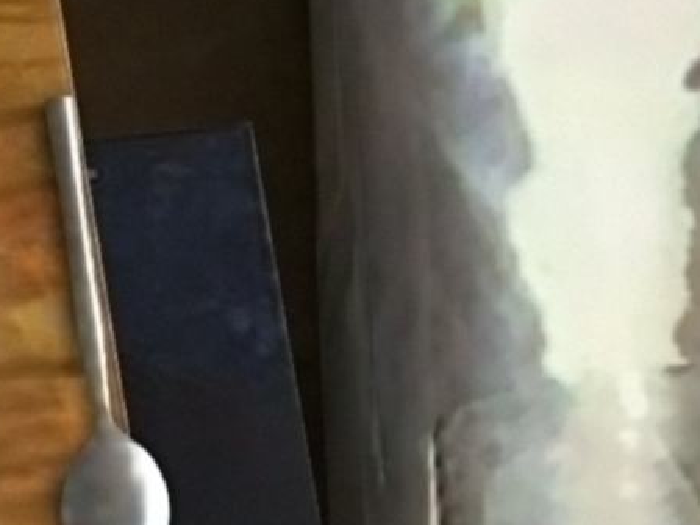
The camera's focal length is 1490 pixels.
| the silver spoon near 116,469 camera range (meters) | 0.467 |
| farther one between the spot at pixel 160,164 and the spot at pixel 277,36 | spot at pixel 277,36 |
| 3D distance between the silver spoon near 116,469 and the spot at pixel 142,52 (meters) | 1.061 |
